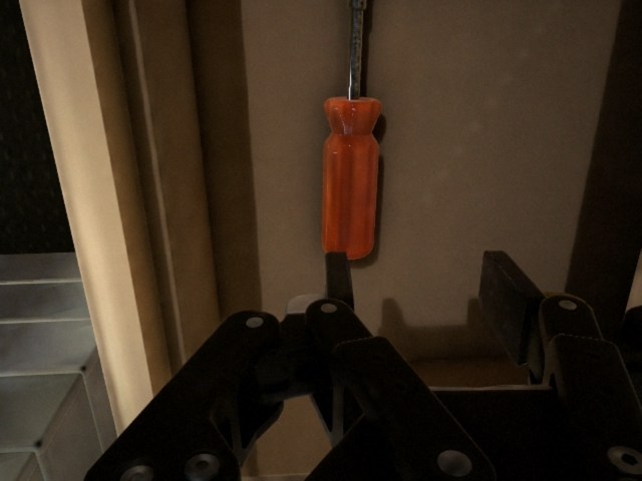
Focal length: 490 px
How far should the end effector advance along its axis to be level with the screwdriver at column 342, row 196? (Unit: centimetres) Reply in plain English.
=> Measured along the approach axis, the fingertips are short of the screwdriver at column 342, row 196 by 9.9 cm.
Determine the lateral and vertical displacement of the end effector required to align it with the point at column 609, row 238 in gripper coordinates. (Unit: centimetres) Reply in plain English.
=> The sideways and vertical offset from the gripper's axis to the point at column 609, row 238 is 15.3 cm right and 4.1 cm down.
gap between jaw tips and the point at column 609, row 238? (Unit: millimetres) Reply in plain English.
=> The gap between the jaw tips and the point at column 609, row 238 is about 210 mm.
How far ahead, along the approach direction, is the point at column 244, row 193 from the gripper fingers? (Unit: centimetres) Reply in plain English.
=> Along the gripper's pointing direction, the point at column 244, row 193 lies ahead of the fingertips by 12.3 cm.
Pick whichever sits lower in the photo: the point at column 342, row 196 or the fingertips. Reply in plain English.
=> The fingertips are lower in the photo.
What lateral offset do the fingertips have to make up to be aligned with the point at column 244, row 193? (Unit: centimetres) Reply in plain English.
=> Measured left/right from the fingertips, the point at column 244, row 193 sits 7.8 cm left.
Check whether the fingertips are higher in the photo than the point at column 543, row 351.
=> Yes.
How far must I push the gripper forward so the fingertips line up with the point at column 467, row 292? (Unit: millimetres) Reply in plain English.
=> Along the gripper's pointing direction, the point at column 467, row 292 lies ahead of the fingertips by 133 mm.
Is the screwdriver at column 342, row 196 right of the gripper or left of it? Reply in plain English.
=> To reach the screwdriver at column 342, row 196, the hand has to go left.
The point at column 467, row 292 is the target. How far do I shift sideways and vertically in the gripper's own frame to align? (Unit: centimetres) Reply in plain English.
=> The alignment correction needed for the point at column 467, row 292 in the gripper's own frame is 6.5 cm right and 7.7 cm down.
